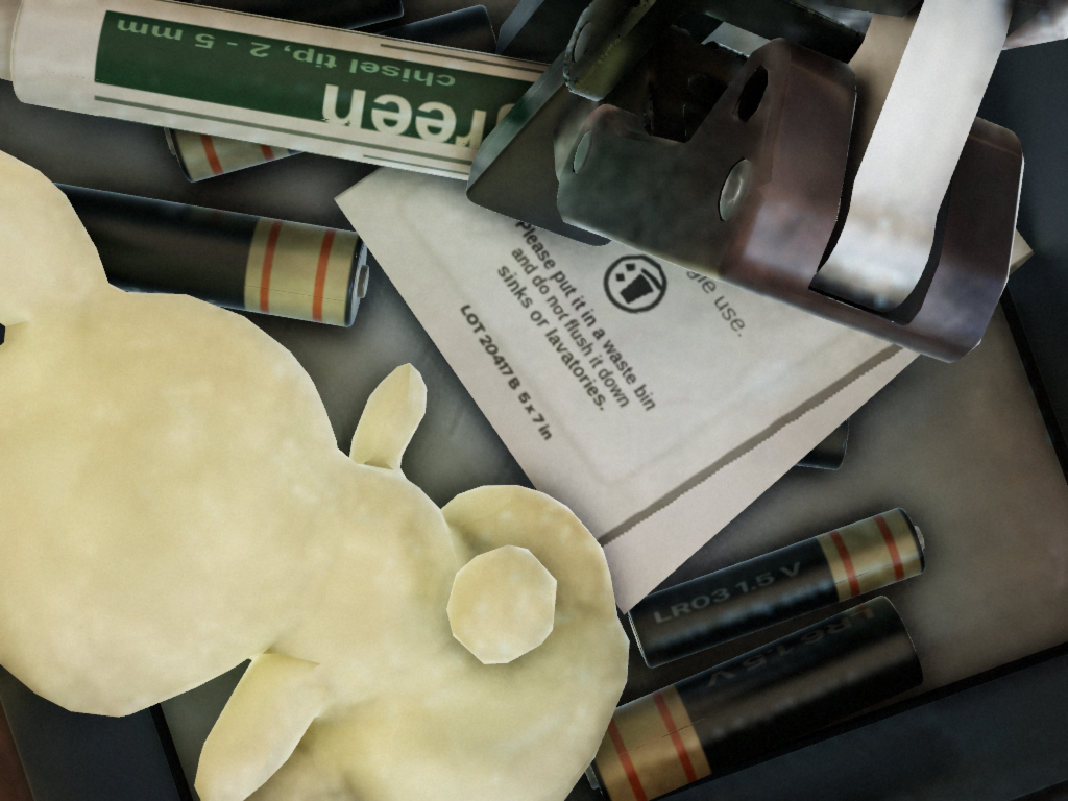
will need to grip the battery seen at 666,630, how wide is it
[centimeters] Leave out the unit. 1.0
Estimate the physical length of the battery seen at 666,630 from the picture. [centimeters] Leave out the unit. 4.4
